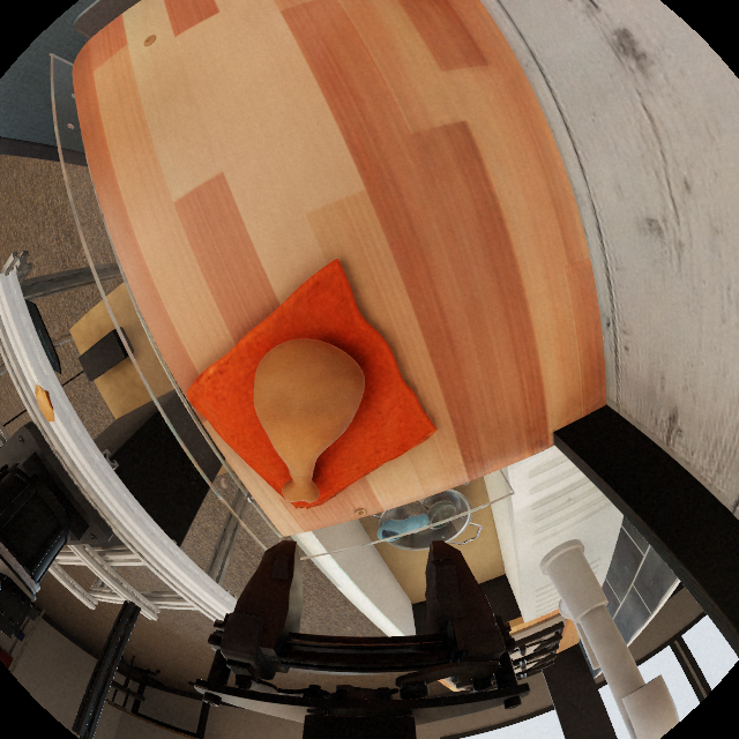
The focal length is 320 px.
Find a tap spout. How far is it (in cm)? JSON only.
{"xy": [611, 640], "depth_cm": 13.6}
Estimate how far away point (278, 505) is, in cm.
19.7
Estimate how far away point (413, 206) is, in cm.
13.7
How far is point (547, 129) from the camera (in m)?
0.120
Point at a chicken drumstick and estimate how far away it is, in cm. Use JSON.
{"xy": [303, 388], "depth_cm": 12.5}
